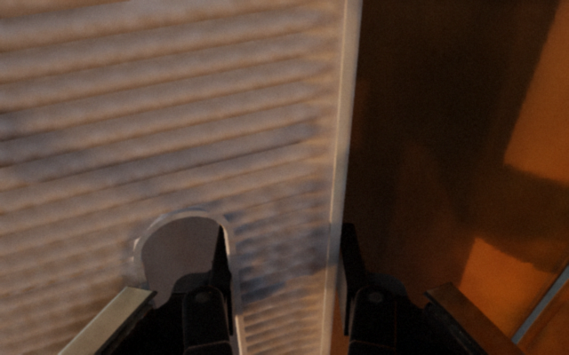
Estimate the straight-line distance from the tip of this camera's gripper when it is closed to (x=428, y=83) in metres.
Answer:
0.095

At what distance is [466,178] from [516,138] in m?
0.035

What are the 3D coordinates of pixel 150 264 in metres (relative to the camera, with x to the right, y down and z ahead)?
(-0.104, 0.067, 0.361)

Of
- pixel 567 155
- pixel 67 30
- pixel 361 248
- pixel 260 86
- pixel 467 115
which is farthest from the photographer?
pixel 361 248

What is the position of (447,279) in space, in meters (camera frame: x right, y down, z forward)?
(0.078, 0.049, 0.223)

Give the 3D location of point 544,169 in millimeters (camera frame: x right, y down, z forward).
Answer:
(87, -3, 156)

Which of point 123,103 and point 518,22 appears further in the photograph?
point 518,22

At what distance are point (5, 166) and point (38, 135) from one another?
0.034 ft

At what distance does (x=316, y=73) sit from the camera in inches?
4.54

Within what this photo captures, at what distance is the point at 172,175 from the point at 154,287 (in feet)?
0.813

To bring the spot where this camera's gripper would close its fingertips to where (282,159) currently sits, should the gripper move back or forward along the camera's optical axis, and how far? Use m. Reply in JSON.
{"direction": "back", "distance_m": 0.055}

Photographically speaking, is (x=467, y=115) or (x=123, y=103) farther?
(x=467, y=115)

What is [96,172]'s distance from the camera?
0.365ft

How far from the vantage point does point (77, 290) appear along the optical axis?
131mm

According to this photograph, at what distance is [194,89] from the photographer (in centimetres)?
10.7

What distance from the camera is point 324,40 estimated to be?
0.365ft

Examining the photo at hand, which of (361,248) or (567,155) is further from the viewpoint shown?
(361,248)

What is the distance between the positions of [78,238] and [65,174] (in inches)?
0.84

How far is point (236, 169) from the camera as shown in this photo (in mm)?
124

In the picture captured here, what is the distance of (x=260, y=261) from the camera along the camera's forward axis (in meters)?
0.149

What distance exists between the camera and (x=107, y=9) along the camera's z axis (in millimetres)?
91

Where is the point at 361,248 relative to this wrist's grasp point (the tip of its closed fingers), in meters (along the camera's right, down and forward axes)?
(0.050, 0.023, 0.129)

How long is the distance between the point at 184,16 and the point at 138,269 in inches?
2.86

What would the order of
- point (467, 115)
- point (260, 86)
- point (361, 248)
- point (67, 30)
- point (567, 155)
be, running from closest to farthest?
point (67, 30)
point (260, 86)
point (567, 155)
point (467, 115)
point (361, 248)

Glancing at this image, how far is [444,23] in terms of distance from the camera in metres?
0.188

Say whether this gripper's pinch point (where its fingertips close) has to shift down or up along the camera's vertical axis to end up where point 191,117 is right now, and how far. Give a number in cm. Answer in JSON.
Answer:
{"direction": "up", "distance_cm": 3.9}

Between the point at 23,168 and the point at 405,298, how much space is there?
11.1 centimetres
